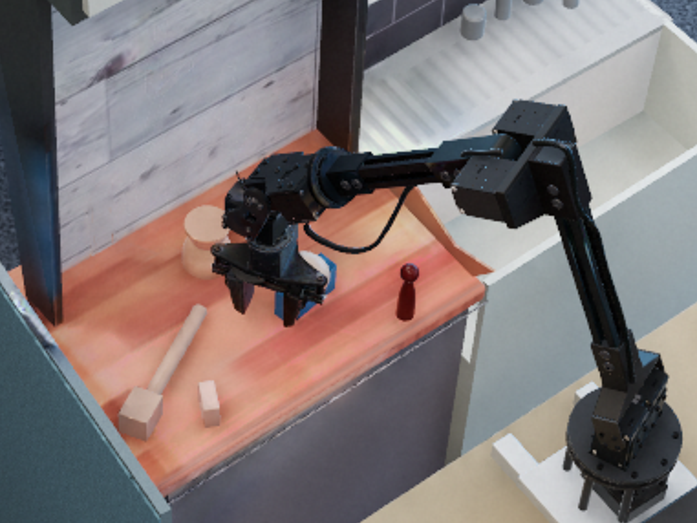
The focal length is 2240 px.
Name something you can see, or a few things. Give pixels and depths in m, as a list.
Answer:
- beige wooden toy (147, 405): 1.886 m

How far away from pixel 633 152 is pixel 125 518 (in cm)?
79.7

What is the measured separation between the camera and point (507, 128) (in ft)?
5.24

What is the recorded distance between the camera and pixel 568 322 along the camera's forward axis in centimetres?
218.6

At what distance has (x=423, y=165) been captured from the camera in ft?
5.37

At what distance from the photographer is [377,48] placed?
2142 millimetres

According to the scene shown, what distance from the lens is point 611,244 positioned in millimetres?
2125

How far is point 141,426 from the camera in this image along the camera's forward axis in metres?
1.88

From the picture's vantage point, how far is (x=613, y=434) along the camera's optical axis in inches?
67.07

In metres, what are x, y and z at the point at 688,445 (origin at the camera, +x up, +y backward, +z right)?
(-0.156, -1.884, 0.289)

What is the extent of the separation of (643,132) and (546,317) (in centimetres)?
27.0

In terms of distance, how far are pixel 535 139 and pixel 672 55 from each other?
0.70 m

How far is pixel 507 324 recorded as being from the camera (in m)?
2.09

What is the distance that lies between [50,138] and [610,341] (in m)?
0.47

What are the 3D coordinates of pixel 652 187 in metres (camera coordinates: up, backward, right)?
(0.070, -2.096, 0.286)
